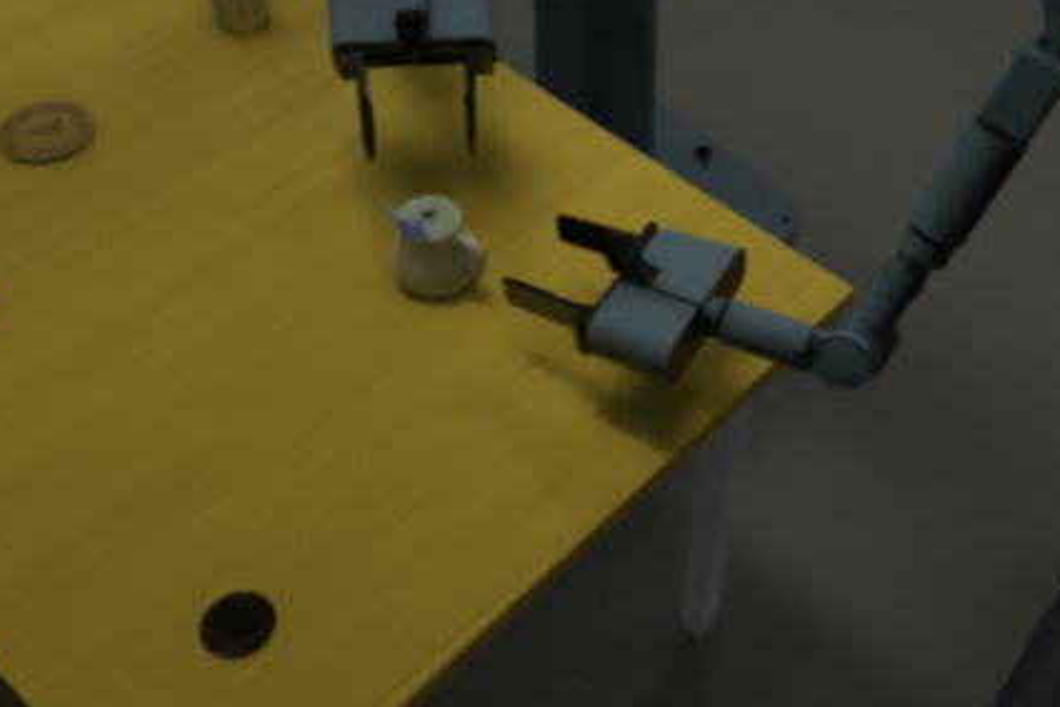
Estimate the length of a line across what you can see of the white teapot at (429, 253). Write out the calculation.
Real size: about 9.5 cm
Edge pixels: (393, 244), (486, 269)
Apparent size = sqrt((486 - 393)^2 + (269 - 244)^2) = 96 px
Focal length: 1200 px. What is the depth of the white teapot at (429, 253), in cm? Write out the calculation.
Distance from the camera = focal length * real size / apparent size = 1200 * 9.5 / 96 = 118.8 cm
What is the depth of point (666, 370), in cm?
103.6
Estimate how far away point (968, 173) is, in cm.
95.4
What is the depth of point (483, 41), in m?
1.15
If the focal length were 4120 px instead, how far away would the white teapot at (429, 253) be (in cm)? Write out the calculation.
Distance from the camera = focal length * real size / apparent size = 4120 * 9.5 / 96 = 407.7 cm
